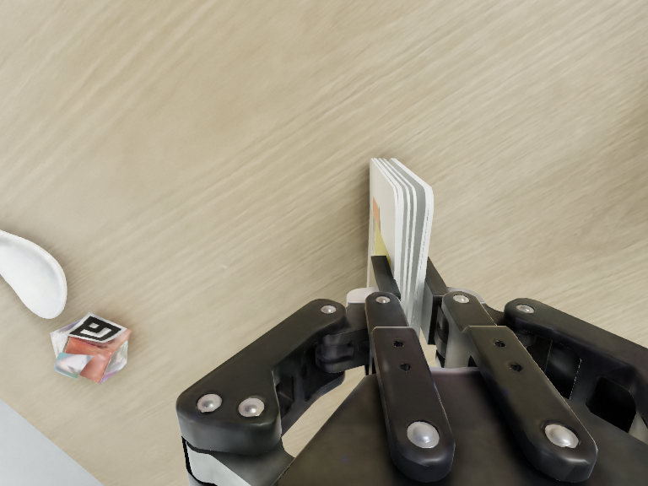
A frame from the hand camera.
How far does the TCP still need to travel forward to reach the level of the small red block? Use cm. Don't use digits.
five centimetres
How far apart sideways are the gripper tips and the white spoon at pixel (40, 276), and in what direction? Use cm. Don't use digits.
left by twenty-three centimetres
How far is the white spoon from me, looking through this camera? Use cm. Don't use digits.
twenty-five centimetres
